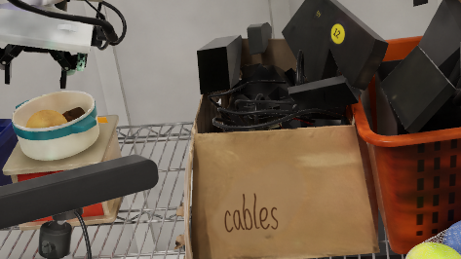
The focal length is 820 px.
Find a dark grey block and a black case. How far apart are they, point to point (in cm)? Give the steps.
Dark grey block: pixel (261, 32), depth ≈ 128.7 cm
Black case: pixel (407, 85), depth ≈ 104.9 cm
Difference in the image plane ≈ 21.6 cm
Depth difference = 128.7 - 104.9 = 23.8 cm
Straight-line distance = sqrt(difference in the image plane^2 + depth difference^2) = sqrt(21.6^2 + 23.8^2) = 32.1 cm
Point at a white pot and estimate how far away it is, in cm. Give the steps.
Position in the image: (62, 138)
Edges: (17, 136), (97, 114)
Span in pixels = sqrt((97 - 17)^2 + (136 - 114)^2) = 83 px
True span ≈ 12.0 cm
Distance from the camera = focal length * true span / span in pixels = 820 * 12.0 / 83 = 118.6 cm
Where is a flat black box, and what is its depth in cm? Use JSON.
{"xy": [330, 40], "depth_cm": 116.9}
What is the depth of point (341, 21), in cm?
115.5
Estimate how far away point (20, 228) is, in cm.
126.8
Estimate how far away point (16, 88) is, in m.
2.09
